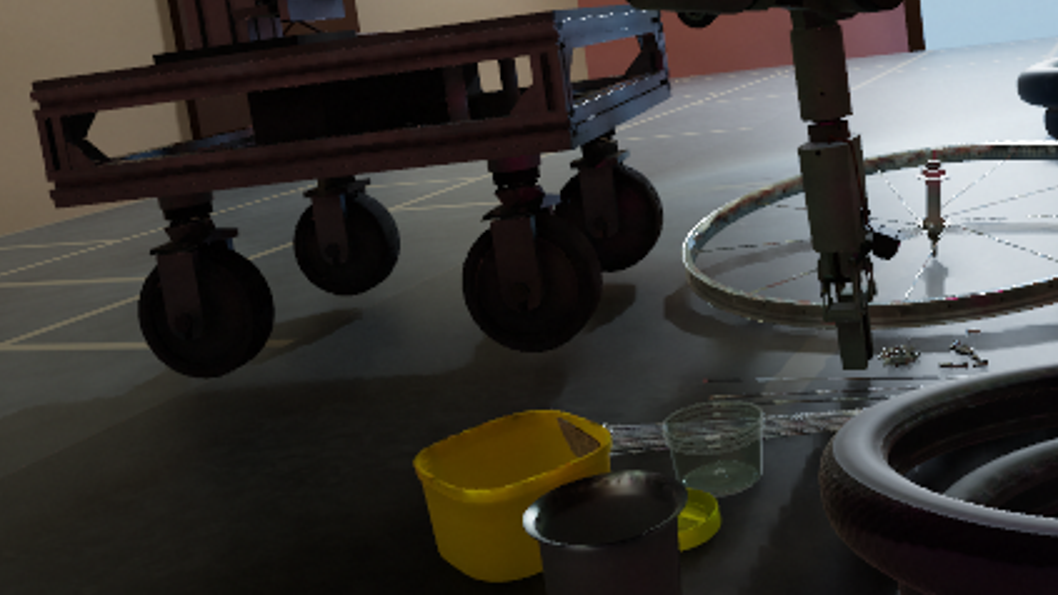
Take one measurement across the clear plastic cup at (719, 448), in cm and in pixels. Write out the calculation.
Real span ≈ 6.9 cm
Opposite edges: (670, 448), (762, 448)
Apparent span = 762 - 670 = 92 px
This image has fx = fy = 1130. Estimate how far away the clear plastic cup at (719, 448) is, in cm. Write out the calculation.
Depth = focal length × real span / apparent span = 1130 × 6.9 / 92 = 84.8 cm
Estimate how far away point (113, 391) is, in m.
1.34
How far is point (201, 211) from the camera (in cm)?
126.4
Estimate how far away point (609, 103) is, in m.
1.29
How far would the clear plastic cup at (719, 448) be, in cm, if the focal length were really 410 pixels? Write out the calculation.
Depth = focal length × real span / apparent span = 410 × 6.9 / 92 = 30.8 cm
